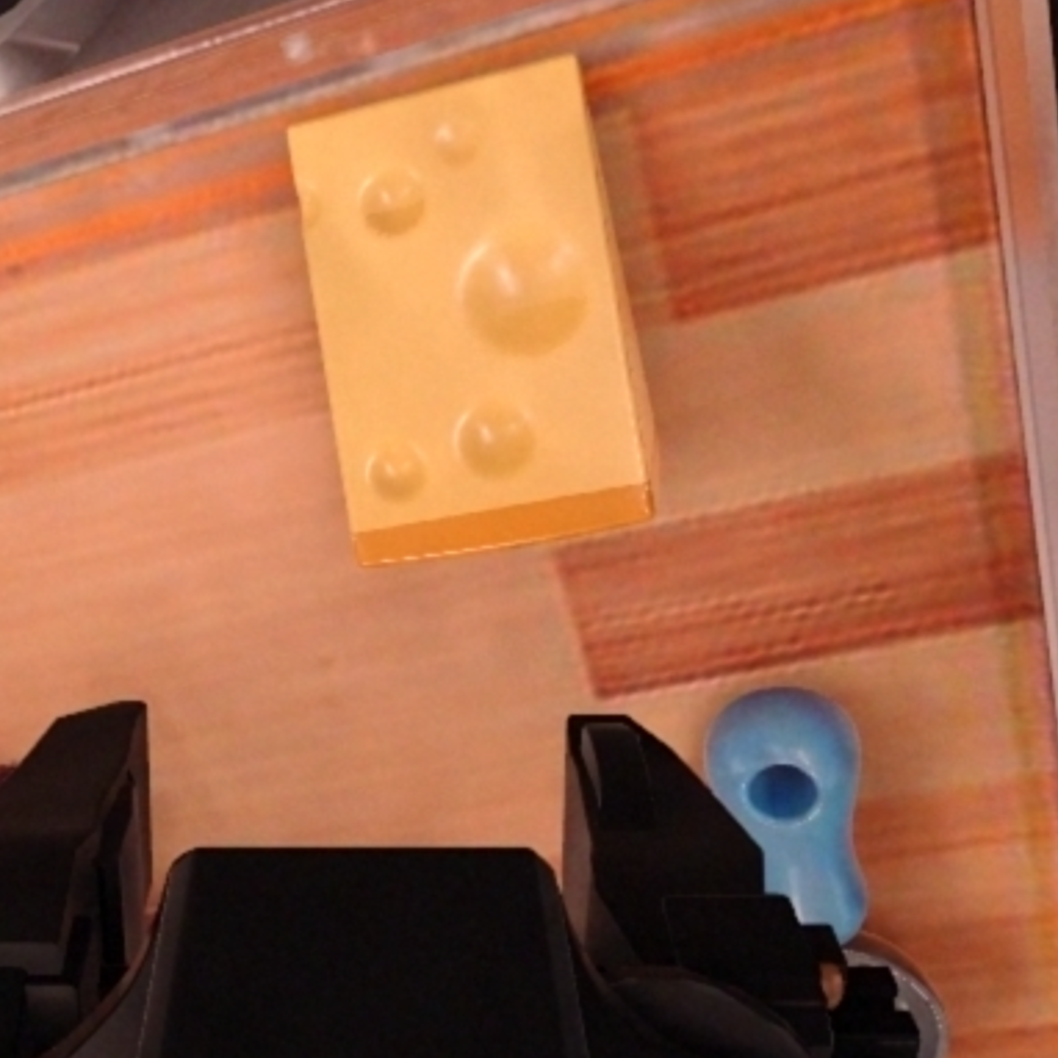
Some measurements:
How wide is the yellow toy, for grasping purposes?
1.5 inches
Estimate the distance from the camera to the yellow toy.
7.8 inches
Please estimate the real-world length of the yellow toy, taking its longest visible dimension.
2.3 inches
